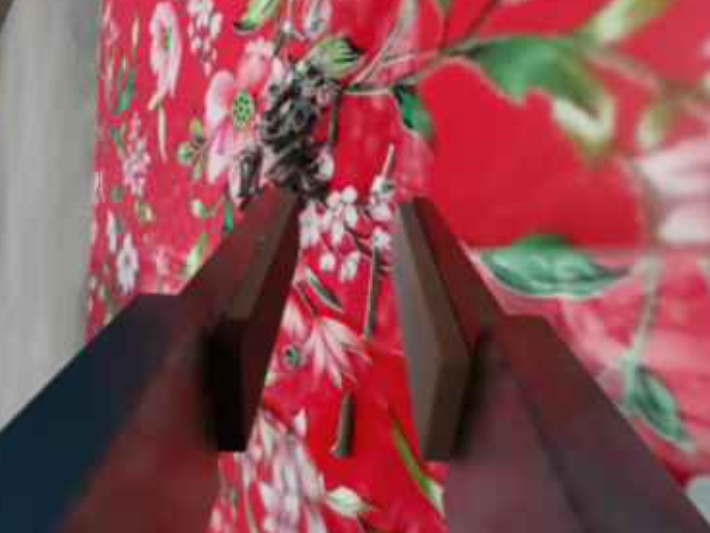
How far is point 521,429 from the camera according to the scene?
3.0 cm

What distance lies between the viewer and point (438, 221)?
71 mm

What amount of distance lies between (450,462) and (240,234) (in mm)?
40

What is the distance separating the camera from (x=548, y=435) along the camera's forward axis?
0.089 ft

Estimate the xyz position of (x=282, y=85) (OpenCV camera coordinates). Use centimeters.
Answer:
(-3.4, -8.5, 18.1)

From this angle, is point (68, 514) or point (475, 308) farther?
point (475, 308)

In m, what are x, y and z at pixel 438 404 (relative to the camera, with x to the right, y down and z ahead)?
(0.009, 0.014, 0.044)

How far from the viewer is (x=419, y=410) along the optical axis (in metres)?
0.050

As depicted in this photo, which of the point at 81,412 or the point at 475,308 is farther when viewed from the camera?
the point at 475,308

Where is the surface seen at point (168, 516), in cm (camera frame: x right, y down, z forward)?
(-1.4, 1.9, 3.5)

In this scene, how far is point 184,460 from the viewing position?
0.037m

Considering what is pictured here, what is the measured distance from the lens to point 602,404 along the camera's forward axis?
0.030 meters

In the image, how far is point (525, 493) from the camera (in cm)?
2.9

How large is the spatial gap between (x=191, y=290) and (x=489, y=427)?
0.034 m

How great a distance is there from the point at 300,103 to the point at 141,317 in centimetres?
16.1

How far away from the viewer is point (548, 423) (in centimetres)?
2.8

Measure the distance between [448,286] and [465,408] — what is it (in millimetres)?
15

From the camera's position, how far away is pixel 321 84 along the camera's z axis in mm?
169

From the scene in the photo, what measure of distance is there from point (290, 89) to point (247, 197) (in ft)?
0.205
